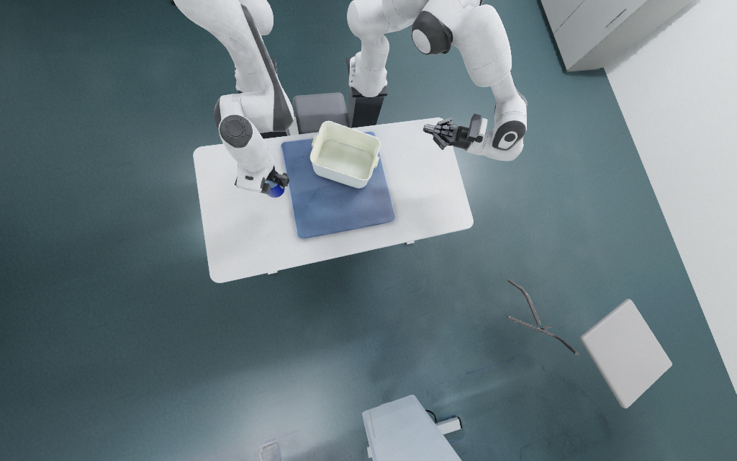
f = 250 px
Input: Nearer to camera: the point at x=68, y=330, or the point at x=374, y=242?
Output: the point at x=374, y=242
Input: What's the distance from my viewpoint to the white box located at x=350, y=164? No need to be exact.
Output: 1.1 m
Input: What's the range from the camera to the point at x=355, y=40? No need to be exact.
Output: 2.2 m
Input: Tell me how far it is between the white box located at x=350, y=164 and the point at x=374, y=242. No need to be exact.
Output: 0.4 m
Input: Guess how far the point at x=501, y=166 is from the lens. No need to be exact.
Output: 2.2 m
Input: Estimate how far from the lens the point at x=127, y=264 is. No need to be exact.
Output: 1.6 m
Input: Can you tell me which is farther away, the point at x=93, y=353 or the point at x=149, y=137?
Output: the point at x=149, y=137
